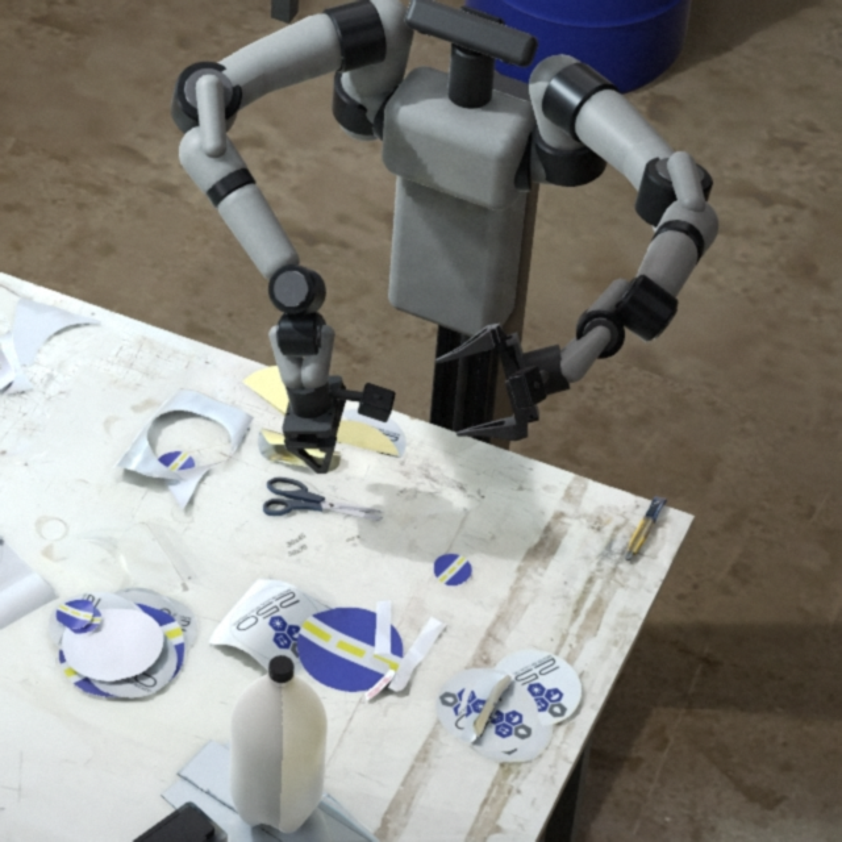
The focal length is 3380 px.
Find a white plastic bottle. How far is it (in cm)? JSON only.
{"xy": [282, 800], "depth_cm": 407.4}
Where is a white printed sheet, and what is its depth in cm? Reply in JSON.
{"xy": [274, 619], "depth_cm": 436.0}
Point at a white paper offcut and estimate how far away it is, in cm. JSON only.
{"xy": [238, 426], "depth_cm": 460.7}
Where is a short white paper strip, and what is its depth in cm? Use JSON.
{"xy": [386, 649], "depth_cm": 436.4}
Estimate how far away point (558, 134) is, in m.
4.434
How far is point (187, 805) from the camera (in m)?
4.120
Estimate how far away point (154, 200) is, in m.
6.263
